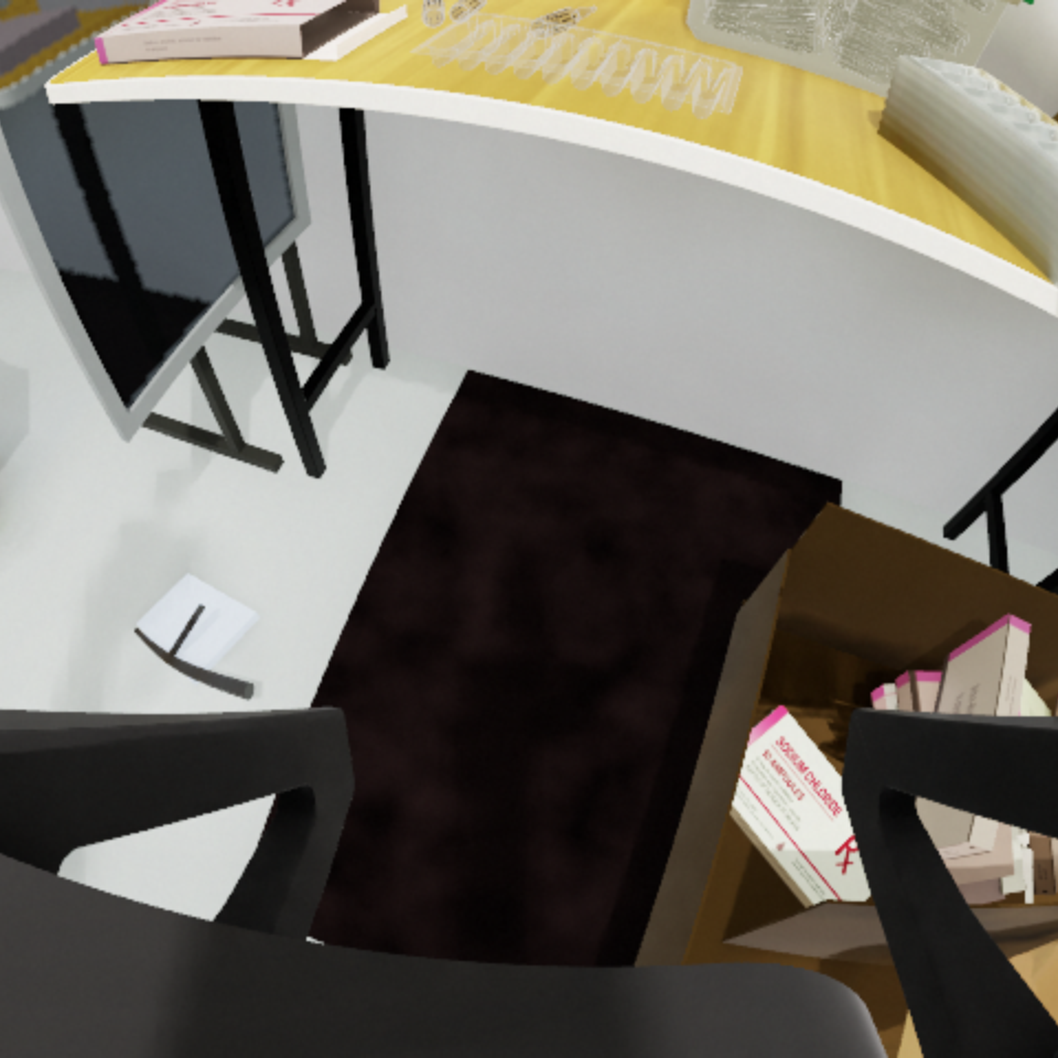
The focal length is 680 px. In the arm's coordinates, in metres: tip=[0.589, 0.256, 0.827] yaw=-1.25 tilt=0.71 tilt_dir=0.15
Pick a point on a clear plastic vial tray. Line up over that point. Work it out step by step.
Clear plastic vial tray: pixel (622, 56)
Where the gripper would land: (513, 870)
Offset right in the image ≈ 0.023 m
Offset up in the image ≈ 0.424 m
Image right, in the arm's axes = (cos(yaw), sin(yaw)) = (cos(-1.25), sin(-1.25)) = (0.315, -0.949)
Image up, in the arm's axes = (-sin(yaw), cos(yaw)) = (0.949, 0.315)
Move = offset right × image right + offset up × image up = 0.023 × (0.315, -0.949) + 0.424 × (0.949, 0.315) = (0.410, 0.112) m
New position = tip + move = (0.589, 0.256) + (0.410, 0.112) = (0.999, 0.368) m
Distance to move = √(0.410² + 0.112²) = 0.425 m
Lined up before the move (within 0.02 m)? 0.425 ≥ 0.02, so no
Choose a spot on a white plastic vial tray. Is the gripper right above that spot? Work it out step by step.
White plastic vial tray: pixel (1032, 192)
Where the gripper would land: (513, 870)
Offset right in the image ≈ 0.266 m
Offset up in the image ≈ 0.311 m
Image right, in the arm's axes = (cos(yaw), sin(yaw)) = (cos(-1.25), sin(-1.25)) = (0.315, -0.949)
Image up, in the arm's axes = (-sin(yaw), cos(yaw)) = (0.949, 0.315)
Move = offset right × image right + offset up × image up = 0.266 × (0.315, -0.949) + 0.311 × (0.949, 0.315) = (0.379, -0.154) m
New position = tip + move = (0.589, 0.256) + (0.379, -0.154) = (0.968, 0.102) m
Distance to move = √(0.379² + (-0.154)²) = 0.409 m
Lined up (within 0.02 m)? 0.409 ≥ 0.02, so no
